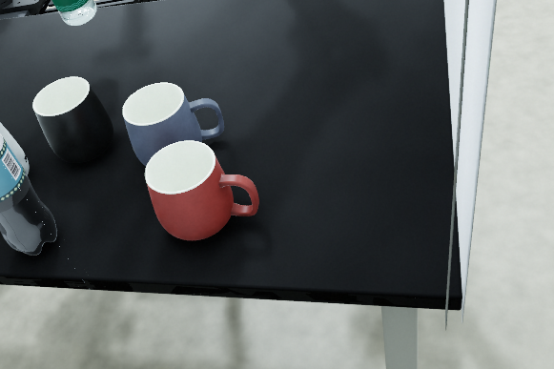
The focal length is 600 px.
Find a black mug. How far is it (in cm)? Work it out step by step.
Location: (75, 122)
Opposite edges: (54, 81), (93, 158)
Span in pixels = sqrt((93 - 54)**2 + (158 - 81)**2) = 86 px
Real span ~ 12.2 cm
Distance = focal length * real span / span in pixels = 600 * 12.2 / 86 = 85.1 cm
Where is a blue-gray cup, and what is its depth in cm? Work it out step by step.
Location: (151, 118)
Opposite edges: (127, 133), (211, 99)
Span in pixels = sqrt((211 - 127)**2 + (133 - 99)**2) = 91 px
Real span ~ 11.5 cm
Distance = focal length * real span / span in pixels = 600 * 11.5 / 91 = 75.8 cm
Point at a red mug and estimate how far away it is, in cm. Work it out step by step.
Location: (202, 196)
Opposite edges: (176, 142), (220, 229)
Span in pixels = sqrt((220 - 176)**2 + (229 - 142)**2) = 97 px
Real span ~ 11.3 cm
Distance = focal length * real span / span in pixels = 600 * 11.3 / 97 = 69.9 cm
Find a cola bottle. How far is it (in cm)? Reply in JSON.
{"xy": [27, 227], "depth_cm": 71.6}
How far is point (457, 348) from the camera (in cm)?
130.8
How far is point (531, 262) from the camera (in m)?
1.398
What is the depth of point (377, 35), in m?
0.883
